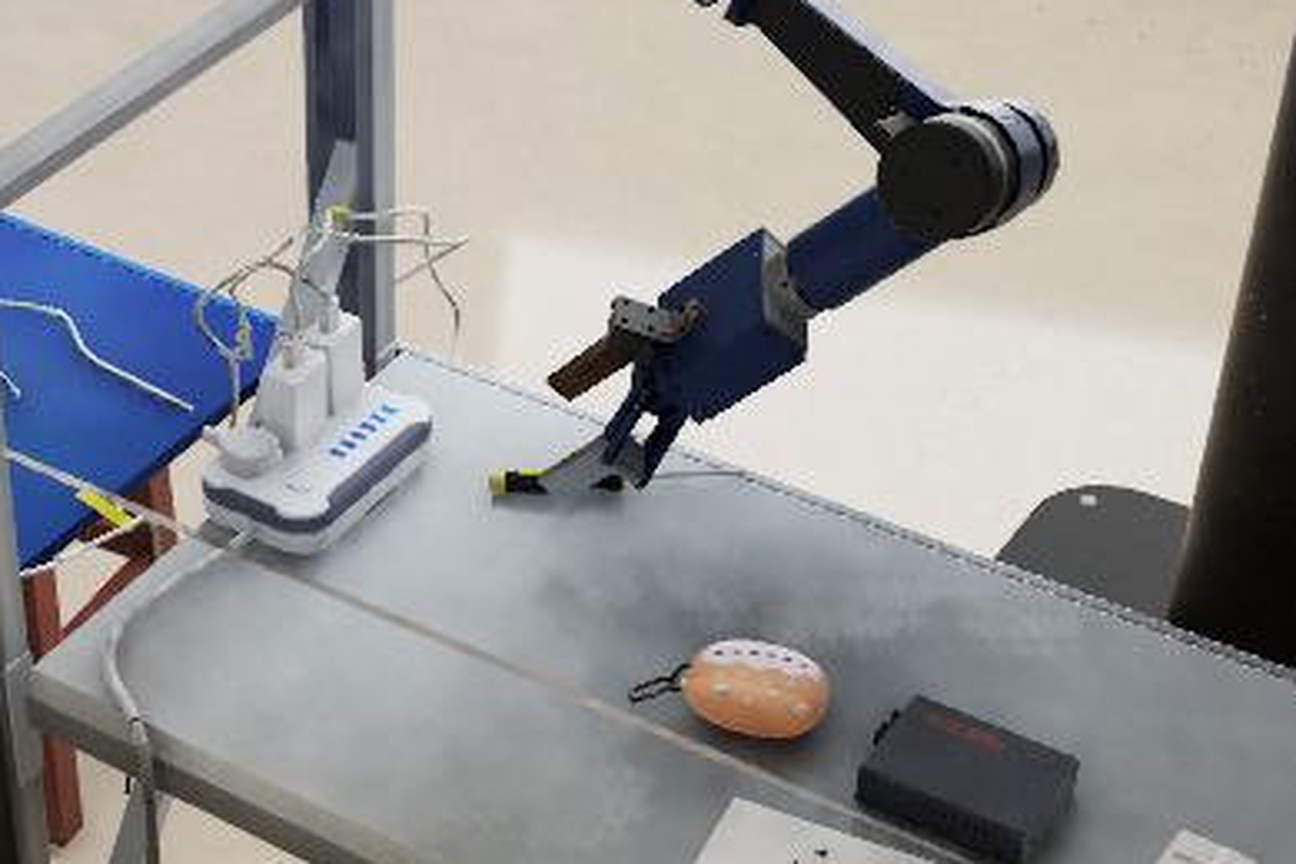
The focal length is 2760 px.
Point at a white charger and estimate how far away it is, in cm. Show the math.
Pixel: (300, 367)
Edges: (294, 328), (294, 451)
Size in pixels = 451 - 328 = 123 px
True size ≈ 7.8 cm
Depth = focal length * true size / size in pixels = 2760 * 7.8 / 123 = 175.0 cm
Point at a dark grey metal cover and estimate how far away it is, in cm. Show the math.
Pixel: (918, 775)
Edges: (877, 743), (1042, 812)
Size in pixels = sqrt((1042 - 877)^2 + (812 - 743)^2) = 179 px
True size ≈ 9.3 cm
Depth = focal length * true size / size in pixels = 2760 * 9.3 / 179 = 143.4 cm
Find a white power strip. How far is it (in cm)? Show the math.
Pixel: (300, 520)
Edges: (223, 524), (431, 418)
Size in pixels = sqrt((431 - 223)^2 + (524 - 418)^2) = 233 px
True size ≈ 15.1 cm
Depth = focal length * true size / size in pixels = 2760 * 15.1 / 233 = 178.9 cm
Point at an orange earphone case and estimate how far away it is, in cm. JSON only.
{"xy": [795, 686], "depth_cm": 152.0}
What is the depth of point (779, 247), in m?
1.59
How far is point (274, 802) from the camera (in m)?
1.53
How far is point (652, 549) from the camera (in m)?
1.67
